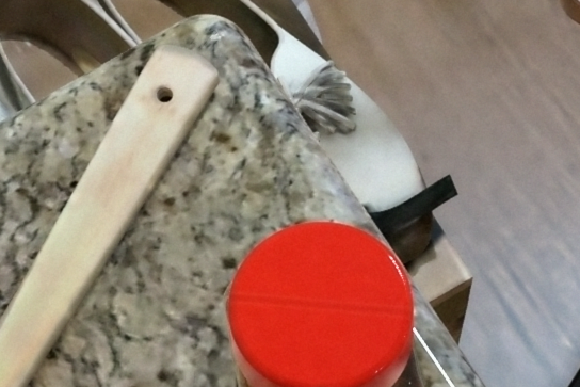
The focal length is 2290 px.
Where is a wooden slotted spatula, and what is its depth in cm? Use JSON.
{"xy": [28, 342], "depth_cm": 83.5}
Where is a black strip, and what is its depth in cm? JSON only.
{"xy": [397, 214], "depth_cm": 123.0}
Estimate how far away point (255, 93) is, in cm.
87.4
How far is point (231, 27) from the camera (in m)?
0.890
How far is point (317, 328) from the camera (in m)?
0.680
